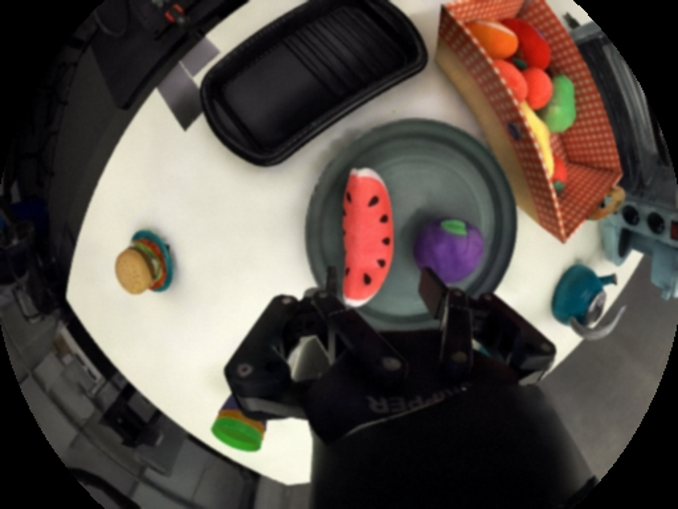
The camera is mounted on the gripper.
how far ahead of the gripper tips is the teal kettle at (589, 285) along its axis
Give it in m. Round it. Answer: around 0.04 m
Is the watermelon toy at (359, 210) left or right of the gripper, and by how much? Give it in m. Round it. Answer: left: 0.01 m
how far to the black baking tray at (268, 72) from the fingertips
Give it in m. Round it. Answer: around 0.26 m
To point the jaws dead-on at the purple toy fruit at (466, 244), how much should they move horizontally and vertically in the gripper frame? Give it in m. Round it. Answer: right: 0.10 m, up: 0.01 m
